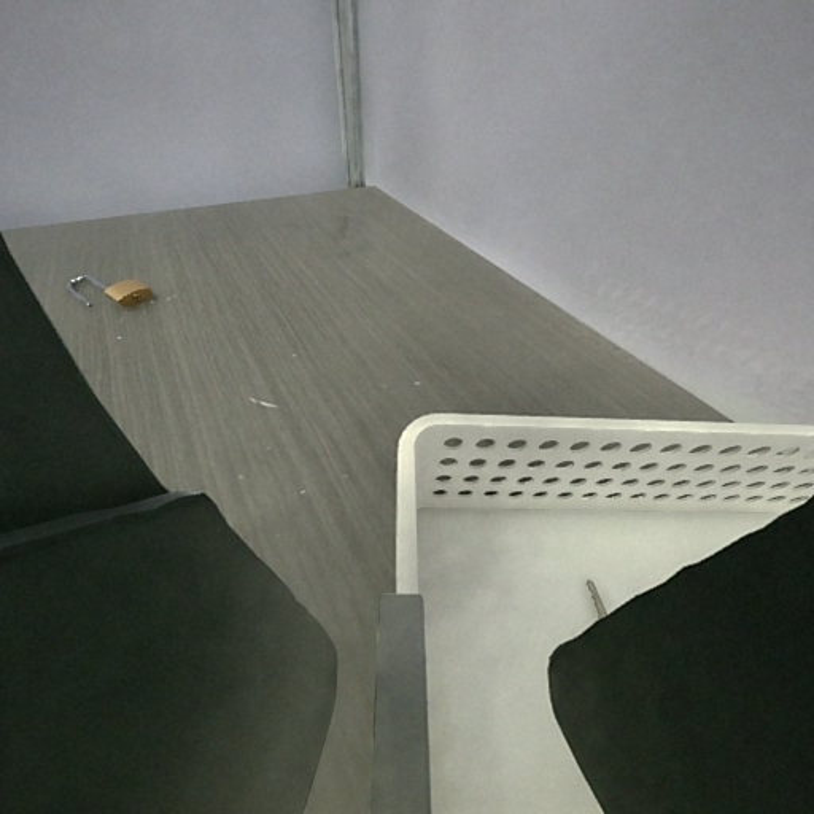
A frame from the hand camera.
[request] Please find the distance between the brass padlock located at (134, 288) and the gripper's fingertips.
(A) 165 cm
(B) 39 cm
(C) 80 cm
[reply] (B)
[request] In the gripper's own frame, what is the left/right and up/down move toward the surface at (404, 466)?
(A) left by 1 cm, down by 3 cm
(B) left by 1 cm, up by 3 cm
[reply] (B)
[request] Which direction, left or right, aligns the end effector with the surface at (730, 264)?
(A) right
(B) left
[reply] (A)
